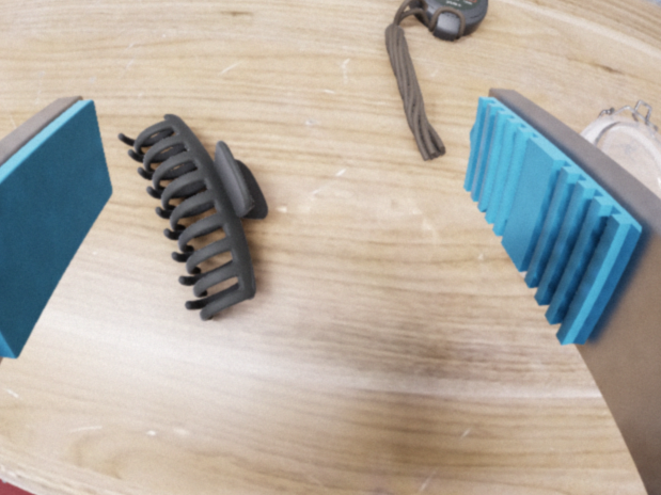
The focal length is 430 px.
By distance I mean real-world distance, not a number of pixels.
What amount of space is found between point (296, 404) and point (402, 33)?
0.231m

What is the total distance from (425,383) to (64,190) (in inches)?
8.14

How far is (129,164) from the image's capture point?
23.2cm

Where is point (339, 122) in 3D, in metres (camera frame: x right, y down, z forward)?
(0.006, -0.074, 0.248)

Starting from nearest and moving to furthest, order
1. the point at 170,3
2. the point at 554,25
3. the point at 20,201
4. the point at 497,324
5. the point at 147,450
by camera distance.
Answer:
the point at 20,201 < the point at 147,450 < the point at 497,324 < the point at 170,3 < the point at 554,25

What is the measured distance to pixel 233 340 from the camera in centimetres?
22.0

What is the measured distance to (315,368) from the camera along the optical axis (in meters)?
0.221

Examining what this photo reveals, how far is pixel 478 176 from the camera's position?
8.1 cm

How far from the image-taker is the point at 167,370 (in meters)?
0.213

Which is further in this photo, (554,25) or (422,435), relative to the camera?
(554,25)

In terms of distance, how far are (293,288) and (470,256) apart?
0.102 meters

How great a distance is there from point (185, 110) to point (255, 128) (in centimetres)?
4.6

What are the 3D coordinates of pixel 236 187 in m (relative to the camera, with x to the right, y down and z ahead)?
(-0.043, -0.028, 0.194)

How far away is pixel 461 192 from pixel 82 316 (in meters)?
0.229

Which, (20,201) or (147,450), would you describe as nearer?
(20,201)

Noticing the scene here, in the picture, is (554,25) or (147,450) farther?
(554,25)

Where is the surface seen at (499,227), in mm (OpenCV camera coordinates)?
(30, -3, 74)

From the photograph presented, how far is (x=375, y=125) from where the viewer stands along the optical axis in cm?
25.0

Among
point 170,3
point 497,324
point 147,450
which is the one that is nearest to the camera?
point 147,450

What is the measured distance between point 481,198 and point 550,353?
0.655ft

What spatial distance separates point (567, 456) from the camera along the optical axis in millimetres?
224

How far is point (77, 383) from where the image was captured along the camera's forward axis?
0.674 ft

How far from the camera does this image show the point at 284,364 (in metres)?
0.220
